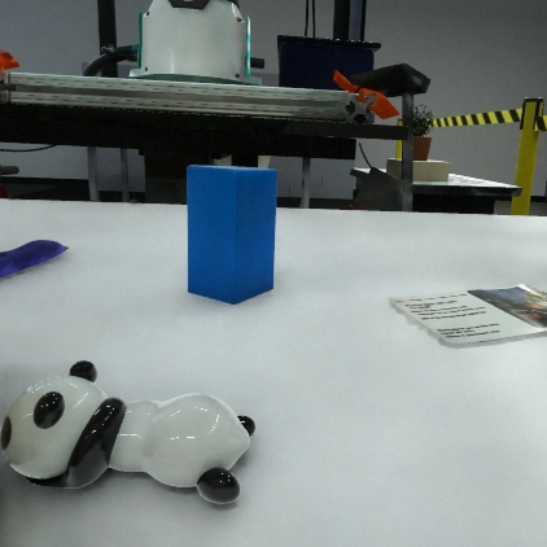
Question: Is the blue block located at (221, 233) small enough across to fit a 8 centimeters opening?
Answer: Yep.

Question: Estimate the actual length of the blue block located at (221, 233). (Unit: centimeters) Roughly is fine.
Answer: Roughly 6 centimeters.

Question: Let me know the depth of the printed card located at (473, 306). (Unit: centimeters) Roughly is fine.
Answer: Close to 22 centimeters.

